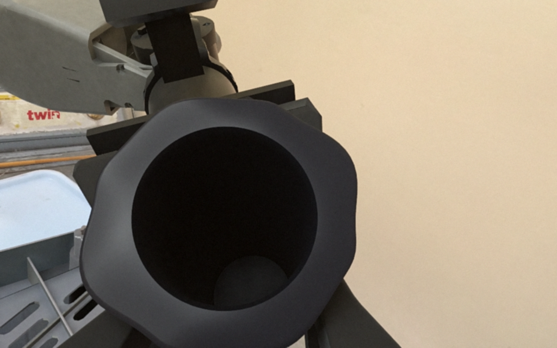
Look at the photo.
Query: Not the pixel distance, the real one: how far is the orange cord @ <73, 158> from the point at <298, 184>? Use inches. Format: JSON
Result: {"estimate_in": 39.2}
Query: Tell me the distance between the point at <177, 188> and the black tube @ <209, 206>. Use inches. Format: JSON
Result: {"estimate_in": 0.7}
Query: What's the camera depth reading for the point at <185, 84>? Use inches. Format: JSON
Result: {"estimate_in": 8.4}
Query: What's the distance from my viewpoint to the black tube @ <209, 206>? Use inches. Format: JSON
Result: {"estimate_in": 3.8}
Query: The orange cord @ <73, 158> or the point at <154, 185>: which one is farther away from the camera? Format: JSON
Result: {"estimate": "orange cord @ <73, 158>"}
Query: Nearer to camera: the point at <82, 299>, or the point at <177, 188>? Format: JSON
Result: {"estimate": "point at <177, 188>"}
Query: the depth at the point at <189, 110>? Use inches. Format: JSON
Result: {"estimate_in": 2.9}
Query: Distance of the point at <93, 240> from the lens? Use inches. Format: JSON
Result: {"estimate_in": 2.5}
